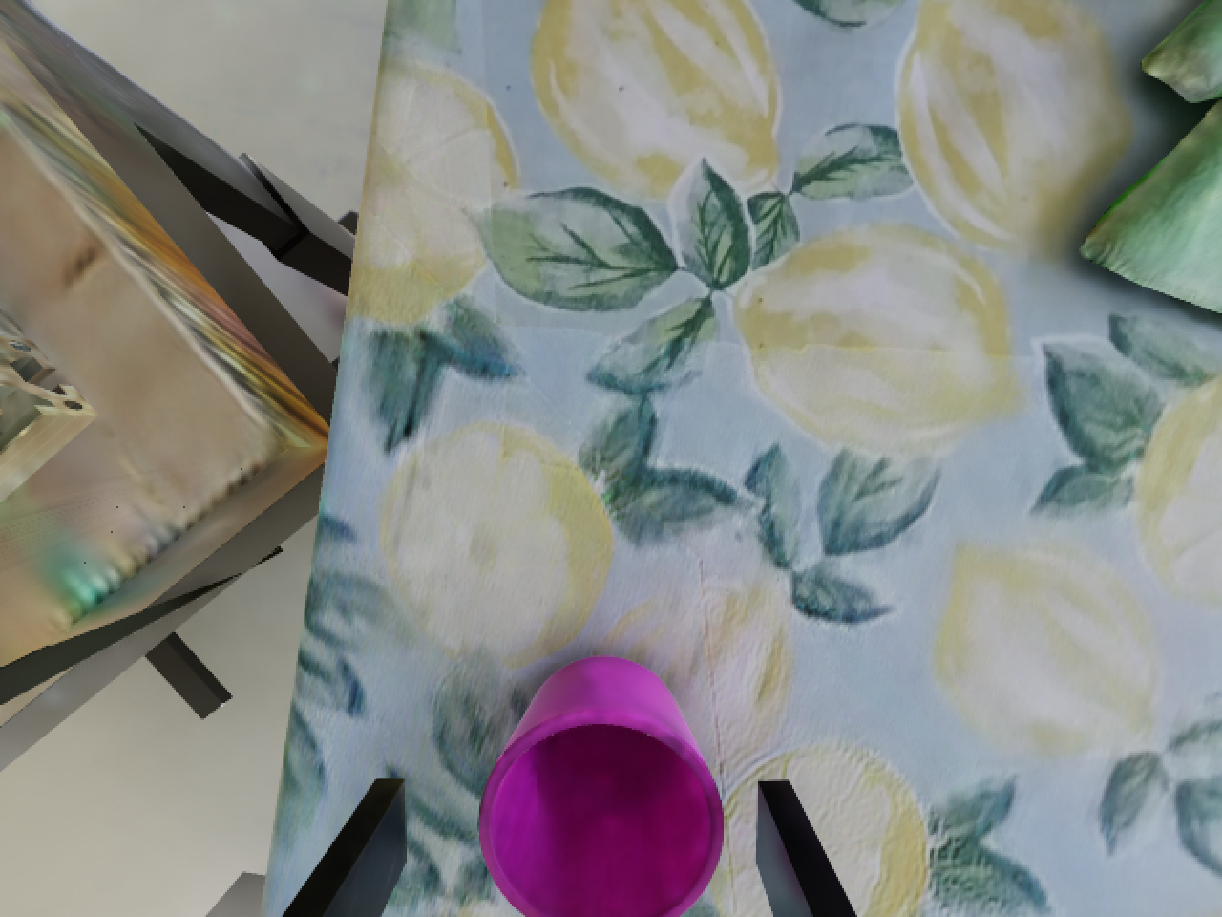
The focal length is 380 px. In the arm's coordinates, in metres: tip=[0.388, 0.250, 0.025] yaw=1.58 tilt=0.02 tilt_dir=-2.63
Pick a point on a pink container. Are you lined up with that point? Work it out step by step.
Pink container: pixel (638, 835)
Going straight down, the gripper lands at: (589, 713)
Gap right in the picture ≈ 0.015 m
Gap up in the picture ≈ -0.026 m
Picture right, in the arm's axes = (cos(yaw), sin(yaw)) = (cos(1.58), sin(1.58)) = (-0.009, 1.000)
Picture up, in the arm's axes = (-sin(yaw), cos(yaw)) = (-1.000, -0.009)
Move = gap right × picture right + gap up × picture up = 0.015 × (-0.009, 1.000) + (-0.026) × (-1.000, -0.009) = (0.026, 0.015) m
Target = tip + move = (0.388, 0.250) + (0.026, 0.015) = (0.414, 0.265) m
Length of the move = √(0.026² + 0.015²) = 0.030 m
Lined up (within 0.02 m)? 0.030 ≥ 0.02, so no
